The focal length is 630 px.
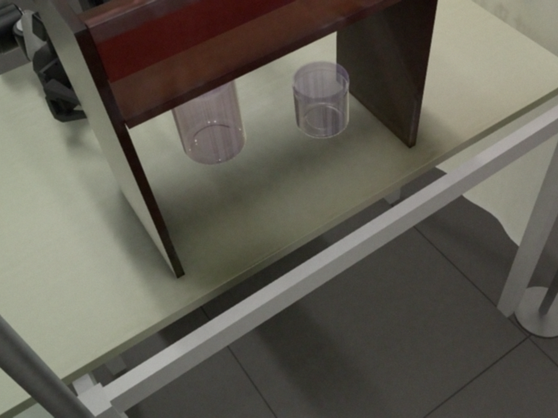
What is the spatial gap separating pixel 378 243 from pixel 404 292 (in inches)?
30.31

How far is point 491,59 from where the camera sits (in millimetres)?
1009

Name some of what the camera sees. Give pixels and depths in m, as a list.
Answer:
- short clear plastic jar (330, 104): 0.882 m

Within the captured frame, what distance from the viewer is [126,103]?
603 millimetres

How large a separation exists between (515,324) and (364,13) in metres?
1.096

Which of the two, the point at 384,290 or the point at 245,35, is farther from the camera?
the point at 384,290

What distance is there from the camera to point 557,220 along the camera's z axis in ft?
5.529

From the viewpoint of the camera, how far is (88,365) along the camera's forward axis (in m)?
0.750

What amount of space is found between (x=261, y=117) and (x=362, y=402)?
2.546ft

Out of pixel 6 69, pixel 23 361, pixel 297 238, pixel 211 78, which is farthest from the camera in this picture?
pixel 6 69

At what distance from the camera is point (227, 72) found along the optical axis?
61.7 centimetres

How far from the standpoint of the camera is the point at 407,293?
1595 mm

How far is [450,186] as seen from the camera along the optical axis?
88.3 centimetres

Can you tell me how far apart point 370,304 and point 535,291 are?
0.415m

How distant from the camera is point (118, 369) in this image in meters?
1.533

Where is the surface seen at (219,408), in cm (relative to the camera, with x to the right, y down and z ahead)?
(-13.6, 46.2, 146.0)

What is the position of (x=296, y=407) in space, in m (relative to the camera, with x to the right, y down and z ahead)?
(0.039, 0.457, 1.443)

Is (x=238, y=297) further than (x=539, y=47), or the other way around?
(x=238, y=297)
